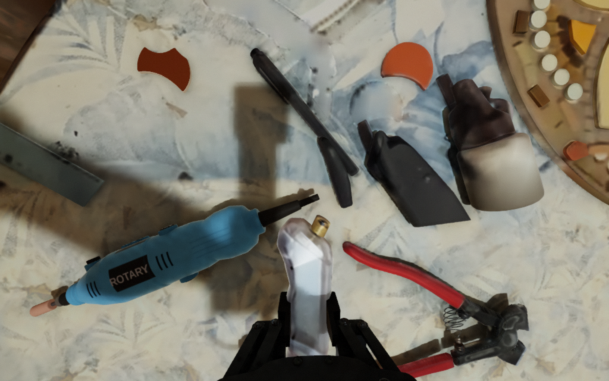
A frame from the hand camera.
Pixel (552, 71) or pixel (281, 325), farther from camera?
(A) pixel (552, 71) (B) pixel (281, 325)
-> A
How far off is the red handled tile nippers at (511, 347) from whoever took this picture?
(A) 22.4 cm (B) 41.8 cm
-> A
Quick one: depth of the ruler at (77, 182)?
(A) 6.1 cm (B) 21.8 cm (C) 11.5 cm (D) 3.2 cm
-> B
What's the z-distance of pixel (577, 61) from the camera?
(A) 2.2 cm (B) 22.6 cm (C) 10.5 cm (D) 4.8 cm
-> B
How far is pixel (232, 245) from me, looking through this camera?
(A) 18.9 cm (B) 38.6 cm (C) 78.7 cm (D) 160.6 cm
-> A
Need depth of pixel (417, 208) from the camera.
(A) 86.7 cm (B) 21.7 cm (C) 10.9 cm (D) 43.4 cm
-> B
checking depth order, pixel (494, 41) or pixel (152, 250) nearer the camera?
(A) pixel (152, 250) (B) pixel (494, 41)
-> A
